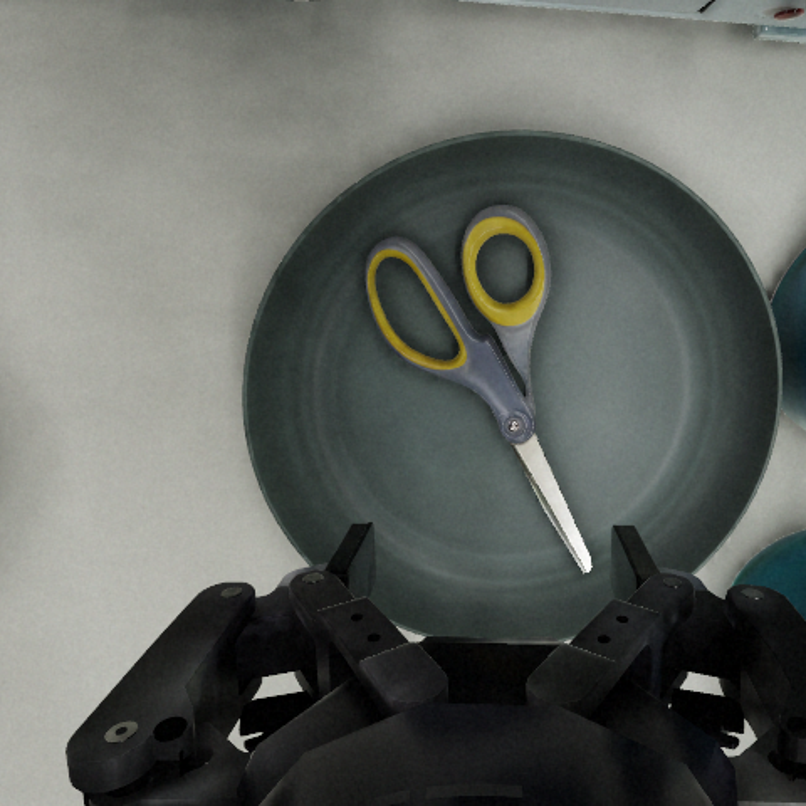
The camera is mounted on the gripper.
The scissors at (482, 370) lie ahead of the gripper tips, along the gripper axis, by 9.7cm.
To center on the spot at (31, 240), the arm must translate left.
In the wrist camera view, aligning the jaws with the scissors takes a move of 0.6cm left and 4.2cm up.
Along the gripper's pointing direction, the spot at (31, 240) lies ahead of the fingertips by 9.7cm.
